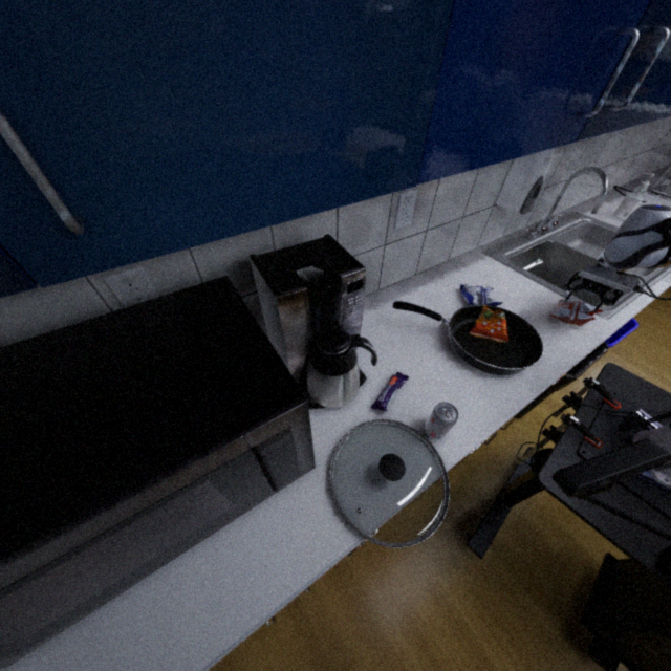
Q1. quick q: the cupboard door at (x=504, y=113) under 300 mm from the cam?
A1. Nope.

Q2. Work out how far point (x=406, y=88) is from the camera's viewpoint. In millimeters, please.
A2. About 311 mm.

Q3. How long would a straight line from point (x=643, y=383) to the cupboard door at (x=504, y=113) be? In millimeters, please.
A3. About 1077 mm.

